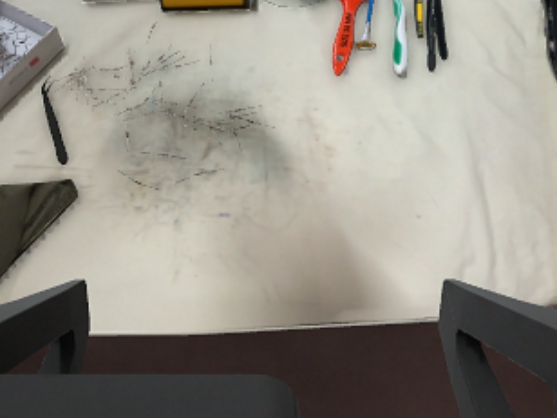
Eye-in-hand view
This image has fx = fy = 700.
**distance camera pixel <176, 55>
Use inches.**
32.1 inches

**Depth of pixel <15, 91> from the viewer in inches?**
30.9 inches

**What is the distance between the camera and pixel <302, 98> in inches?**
30.9 inches

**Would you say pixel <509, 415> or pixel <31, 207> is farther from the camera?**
Pixel <31, 207>

